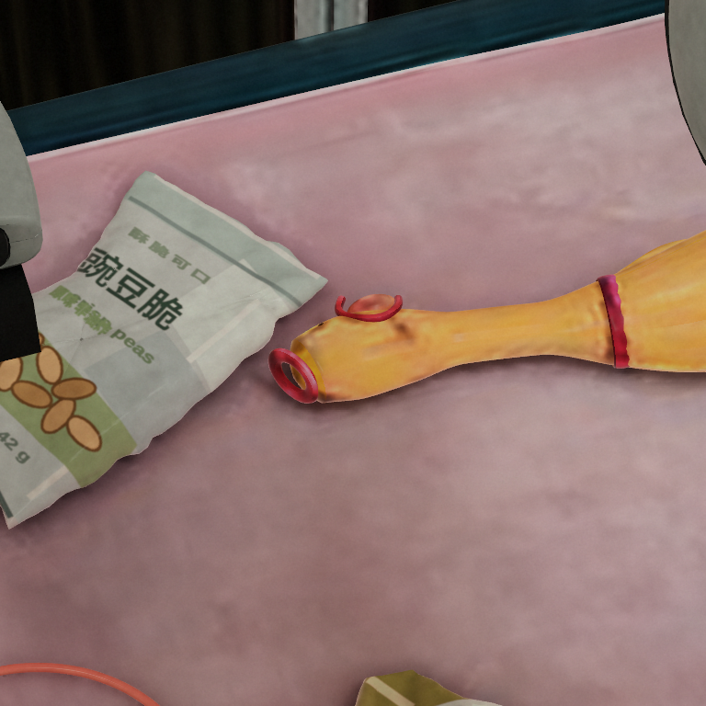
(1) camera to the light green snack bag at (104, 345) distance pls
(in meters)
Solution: Roughly 1.23 m from the viewpoint.
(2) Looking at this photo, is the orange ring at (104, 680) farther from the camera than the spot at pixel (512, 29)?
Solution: nope
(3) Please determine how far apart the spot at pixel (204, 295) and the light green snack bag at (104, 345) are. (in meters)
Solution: That's roughly 0.06 m.
